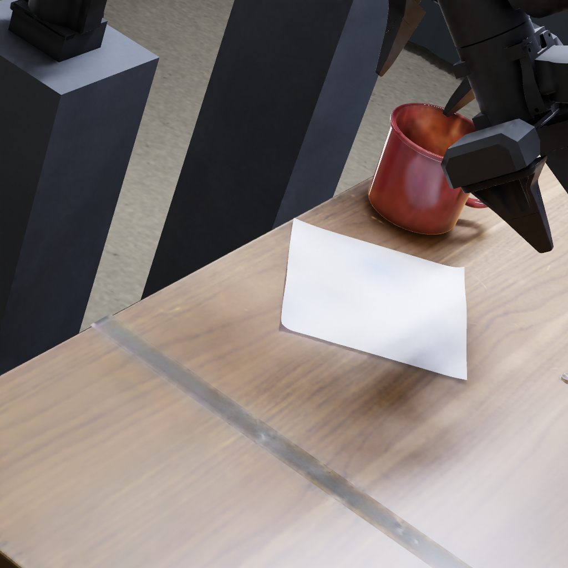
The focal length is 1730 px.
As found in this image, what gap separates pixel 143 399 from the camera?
3.860ft

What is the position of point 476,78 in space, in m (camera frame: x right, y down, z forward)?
(0.138, -0.147, 1.238)

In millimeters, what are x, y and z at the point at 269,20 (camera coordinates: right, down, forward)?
(-17, -297, 1945)

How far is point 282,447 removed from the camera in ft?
3.868

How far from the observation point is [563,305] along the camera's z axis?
1.439 metres

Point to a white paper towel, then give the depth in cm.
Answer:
[329, 279], 136.1 cm

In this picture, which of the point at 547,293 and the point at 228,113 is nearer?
the point at 547,293

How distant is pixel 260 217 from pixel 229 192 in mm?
50

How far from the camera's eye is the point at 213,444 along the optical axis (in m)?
1.160

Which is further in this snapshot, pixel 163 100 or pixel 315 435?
pixel 163 100

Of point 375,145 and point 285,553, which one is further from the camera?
point 375,145

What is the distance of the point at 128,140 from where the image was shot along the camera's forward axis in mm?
1623

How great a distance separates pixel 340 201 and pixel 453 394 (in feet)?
0.816

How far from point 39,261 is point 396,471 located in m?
0.536

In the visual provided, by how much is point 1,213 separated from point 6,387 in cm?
44.8

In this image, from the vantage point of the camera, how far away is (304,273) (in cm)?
135.8

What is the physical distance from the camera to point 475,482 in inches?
47.69

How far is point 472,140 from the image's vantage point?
119.3 cm
